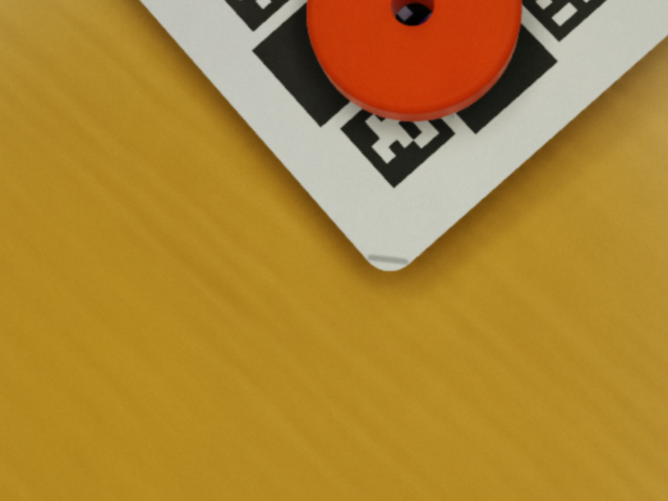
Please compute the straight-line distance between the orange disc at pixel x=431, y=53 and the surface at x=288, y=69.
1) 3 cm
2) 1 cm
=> 1
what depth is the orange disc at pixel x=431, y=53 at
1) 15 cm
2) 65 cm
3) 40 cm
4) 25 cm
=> 1
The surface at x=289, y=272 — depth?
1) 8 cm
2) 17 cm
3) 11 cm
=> 2
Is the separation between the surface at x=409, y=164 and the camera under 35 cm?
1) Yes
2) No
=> 1
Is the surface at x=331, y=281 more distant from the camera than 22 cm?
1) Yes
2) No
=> 2
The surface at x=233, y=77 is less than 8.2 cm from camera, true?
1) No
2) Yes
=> 1
